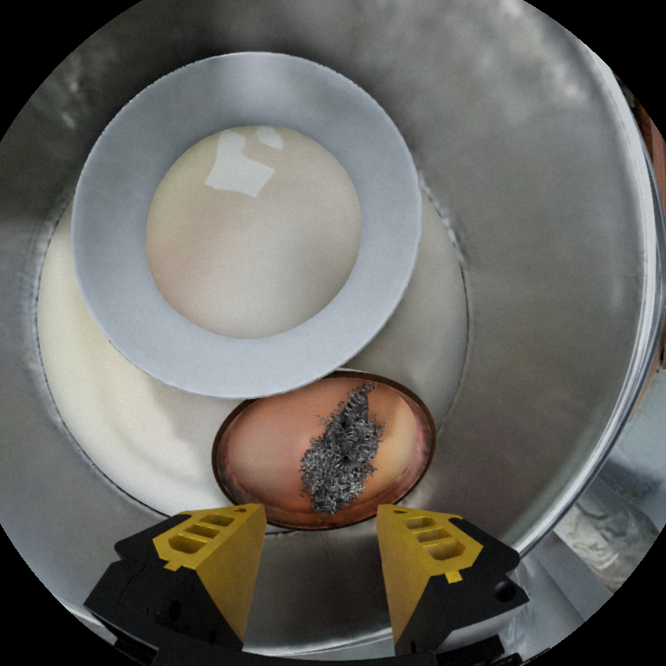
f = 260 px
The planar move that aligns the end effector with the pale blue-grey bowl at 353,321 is 0.014 metres to the right and 0.086 metres up.
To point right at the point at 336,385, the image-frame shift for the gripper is up.
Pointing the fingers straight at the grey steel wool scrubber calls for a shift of 0.005 metres to the right and 0.004 metres up.
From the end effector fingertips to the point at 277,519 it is 0.066 metres.
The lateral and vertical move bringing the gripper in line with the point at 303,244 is 0.008 metres to the left and 0.121 metres up.
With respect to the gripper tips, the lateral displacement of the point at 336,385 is 0.006 metres to the right.
